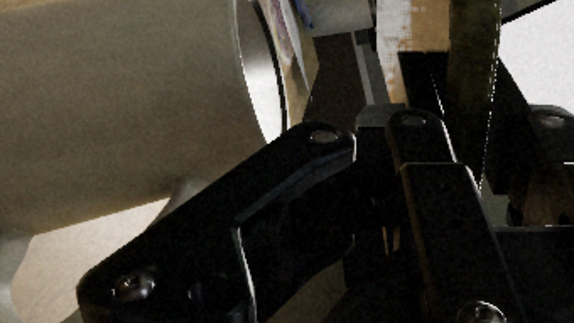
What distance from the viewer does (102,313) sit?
0.086 metres

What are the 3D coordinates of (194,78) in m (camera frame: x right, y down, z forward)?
(-0.027, -0.025, 0.191)

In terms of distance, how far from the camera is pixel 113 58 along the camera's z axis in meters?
0.194

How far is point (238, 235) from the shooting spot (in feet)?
0.329

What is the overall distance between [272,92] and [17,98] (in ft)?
0.280

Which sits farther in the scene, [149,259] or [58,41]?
[58,41]

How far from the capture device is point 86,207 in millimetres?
218

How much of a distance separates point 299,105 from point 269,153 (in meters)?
0.966

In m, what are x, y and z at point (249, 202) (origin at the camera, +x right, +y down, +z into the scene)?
(-0.006, 0.006, 0.104)

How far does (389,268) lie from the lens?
0.094 meters

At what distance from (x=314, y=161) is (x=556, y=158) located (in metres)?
0.044

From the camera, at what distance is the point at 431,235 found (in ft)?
0.286

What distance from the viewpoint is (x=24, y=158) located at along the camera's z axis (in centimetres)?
20.2

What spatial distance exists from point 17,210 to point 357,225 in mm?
133

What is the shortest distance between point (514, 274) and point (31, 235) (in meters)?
0.189

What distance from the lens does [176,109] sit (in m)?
0.194

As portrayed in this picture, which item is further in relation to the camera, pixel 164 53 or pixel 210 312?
pixel 164 53

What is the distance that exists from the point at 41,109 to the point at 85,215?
44 mm

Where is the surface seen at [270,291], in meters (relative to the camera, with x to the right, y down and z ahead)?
(-0.003, 0.023, 0.114)

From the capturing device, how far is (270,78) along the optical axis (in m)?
0.239

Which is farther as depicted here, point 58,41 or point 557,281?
point 58,41
